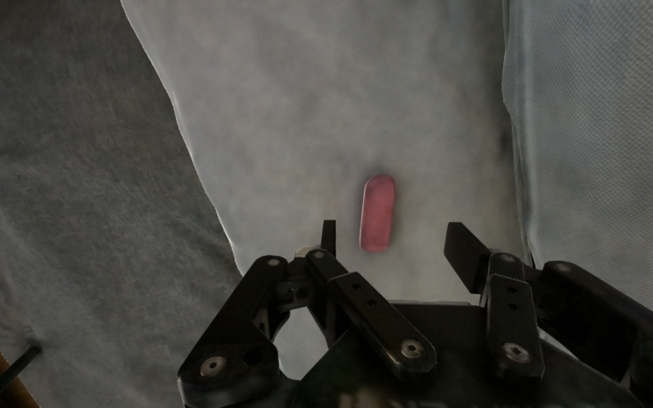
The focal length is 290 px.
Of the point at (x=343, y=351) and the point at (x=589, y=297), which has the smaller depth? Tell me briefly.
The point at (x=343, y=351).
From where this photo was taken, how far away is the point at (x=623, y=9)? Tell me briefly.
The point at (x=623, y=9) sits about 10.7 centimetres away.
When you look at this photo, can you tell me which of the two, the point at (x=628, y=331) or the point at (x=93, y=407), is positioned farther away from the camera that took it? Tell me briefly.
I'd go with the point at (x=93, y=407).
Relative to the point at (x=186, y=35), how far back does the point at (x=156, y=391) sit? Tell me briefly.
Around 36.9 centimetres deeper.
